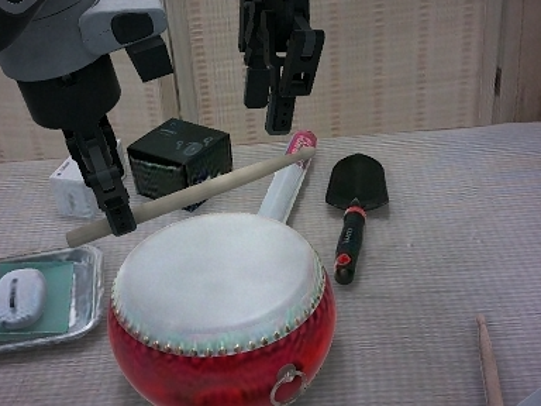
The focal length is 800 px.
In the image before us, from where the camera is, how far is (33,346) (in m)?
0.919

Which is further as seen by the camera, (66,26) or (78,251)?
(78,251)

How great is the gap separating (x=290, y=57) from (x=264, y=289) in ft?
0.815

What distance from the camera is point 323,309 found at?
0.798 m

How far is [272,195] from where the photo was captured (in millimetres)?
1090

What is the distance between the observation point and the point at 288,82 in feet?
2.111

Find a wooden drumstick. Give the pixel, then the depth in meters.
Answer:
(138, 213), 0.721 meters

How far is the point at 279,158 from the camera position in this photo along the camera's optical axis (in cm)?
74.8

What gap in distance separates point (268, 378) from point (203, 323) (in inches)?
3.17

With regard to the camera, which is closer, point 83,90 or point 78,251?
point 83,90

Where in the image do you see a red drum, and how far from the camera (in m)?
(240, 326), 0.739 m

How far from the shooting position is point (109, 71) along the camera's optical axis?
62.6 cm

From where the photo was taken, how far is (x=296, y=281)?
78.6cm

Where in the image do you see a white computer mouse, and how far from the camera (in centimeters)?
[24, 299], 94.9 centimeters

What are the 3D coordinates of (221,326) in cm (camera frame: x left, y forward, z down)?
(4.5, 73.9, 11.3)

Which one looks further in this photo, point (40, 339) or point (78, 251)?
point (78, 251)

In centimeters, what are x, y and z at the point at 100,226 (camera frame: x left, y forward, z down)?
(15.2, 71.6, 2.1)

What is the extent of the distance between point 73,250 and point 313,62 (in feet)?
1.769

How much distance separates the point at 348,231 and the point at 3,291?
429 mm

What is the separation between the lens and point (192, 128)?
118.4 centimetres

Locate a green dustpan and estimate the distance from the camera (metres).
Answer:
(58, 303), 0.985 metres
